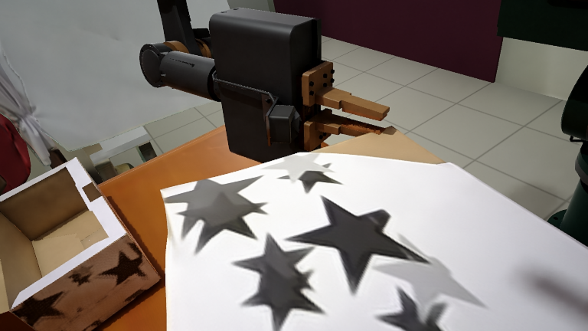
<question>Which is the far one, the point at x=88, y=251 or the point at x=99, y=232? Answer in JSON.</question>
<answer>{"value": "point at x=99, y=232"}</answer>
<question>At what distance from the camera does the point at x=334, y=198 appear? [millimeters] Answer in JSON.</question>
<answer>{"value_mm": 206}</answer>
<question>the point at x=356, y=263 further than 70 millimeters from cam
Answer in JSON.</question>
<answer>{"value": true}</answer>
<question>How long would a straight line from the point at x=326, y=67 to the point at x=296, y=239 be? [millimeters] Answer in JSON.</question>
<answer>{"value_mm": 170}</answer>
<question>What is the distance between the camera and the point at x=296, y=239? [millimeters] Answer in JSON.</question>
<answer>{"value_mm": 175}</answer>
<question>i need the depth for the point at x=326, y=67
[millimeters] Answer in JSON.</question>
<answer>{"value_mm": 295}</answer>
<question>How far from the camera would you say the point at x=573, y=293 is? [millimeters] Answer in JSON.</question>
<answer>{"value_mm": 153}</answer>
